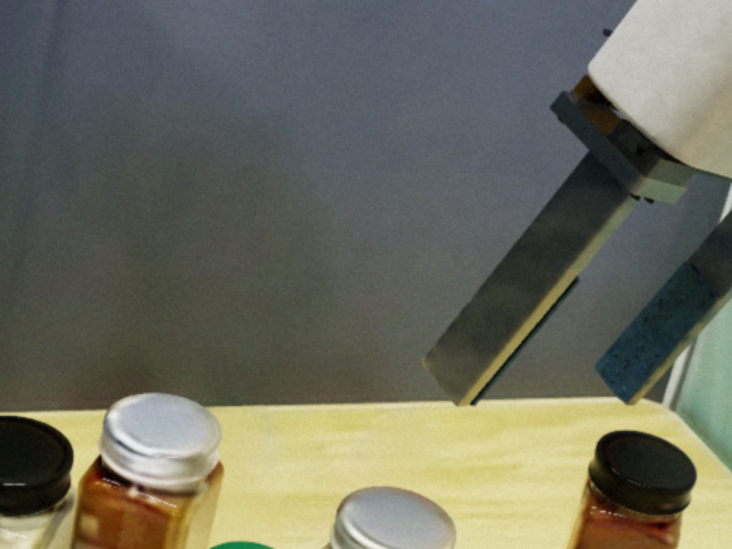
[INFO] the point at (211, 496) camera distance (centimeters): 58
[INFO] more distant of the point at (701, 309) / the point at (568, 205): point at (701, 309)
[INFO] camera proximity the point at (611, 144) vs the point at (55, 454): point at (611, 144)
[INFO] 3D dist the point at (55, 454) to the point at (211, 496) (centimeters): 7
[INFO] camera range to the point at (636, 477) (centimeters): 60
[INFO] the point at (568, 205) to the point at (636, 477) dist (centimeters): 20
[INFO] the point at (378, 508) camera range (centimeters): 55
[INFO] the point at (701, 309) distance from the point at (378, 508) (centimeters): 13
